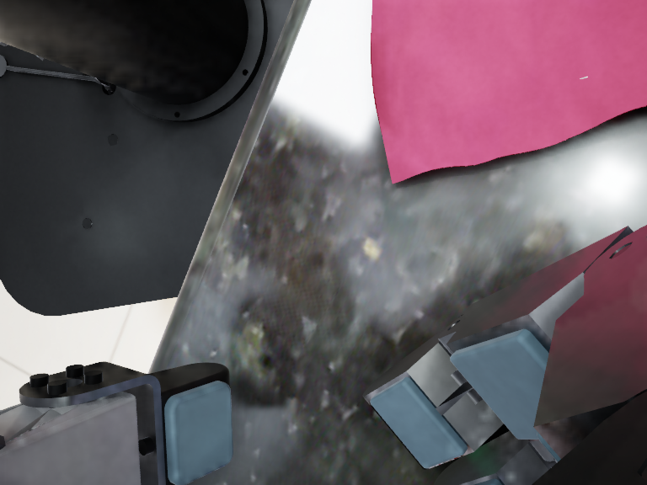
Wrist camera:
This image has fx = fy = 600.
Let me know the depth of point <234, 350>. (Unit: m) 0.184
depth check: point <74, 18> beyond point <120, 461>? Yes.
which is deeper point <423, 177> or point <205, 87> point <205, 87>
